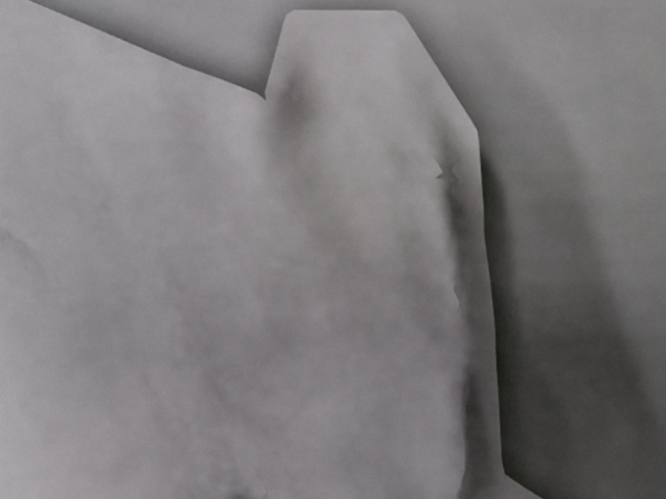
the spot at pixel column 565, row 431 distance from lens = 0.081 metres.
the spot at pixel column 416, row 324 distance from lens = 0.067 metres.
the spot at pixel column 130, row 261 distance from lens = 0.073 metres.
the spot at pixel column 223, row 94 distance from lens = 0.076 metres.
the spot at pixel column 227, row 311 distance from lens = 0.070 metres.
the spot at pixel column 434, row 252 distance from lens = 0.069 metres.
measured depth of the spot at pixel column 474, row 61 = 0.086 metres.
